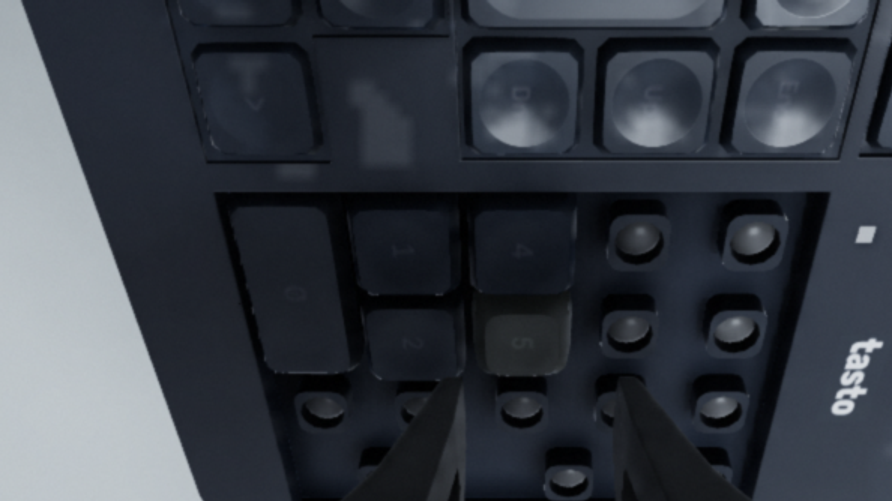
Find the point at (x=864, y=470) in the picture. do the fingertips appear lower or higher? Higher
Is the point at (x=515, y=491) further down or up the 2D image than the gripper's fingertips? Down
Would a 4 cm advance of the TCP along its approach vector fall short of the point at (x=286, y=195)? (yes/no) No
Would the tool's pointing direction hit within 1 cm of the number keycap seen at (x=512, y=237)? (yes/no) No
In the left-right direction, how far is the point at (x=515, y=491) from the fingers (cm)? 0.4 to the left
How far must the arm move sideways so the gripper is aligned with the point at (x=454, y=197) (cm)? 1.4 to the left
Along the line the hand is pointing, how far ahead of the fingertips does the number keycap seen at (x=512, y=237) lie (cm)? 1.6
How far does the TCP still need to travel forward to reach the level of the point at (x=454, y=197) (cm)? 2.0
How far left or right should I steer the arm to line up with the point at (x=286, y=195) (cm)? 4.0 to the left
